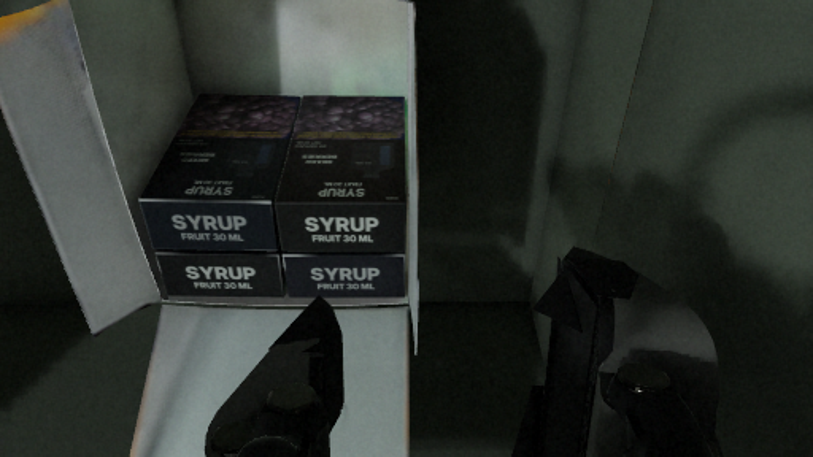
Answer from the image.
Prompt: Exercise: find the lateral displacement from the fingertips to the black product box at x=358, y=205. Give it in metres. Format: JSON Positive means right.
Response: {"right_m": -0.026}

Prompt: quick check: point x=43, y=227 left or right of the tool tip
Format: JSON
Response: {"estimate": "left"}

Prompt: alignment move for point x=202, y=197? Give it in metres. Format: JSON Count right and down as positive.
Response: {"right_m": -0.087, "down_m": -0.005}

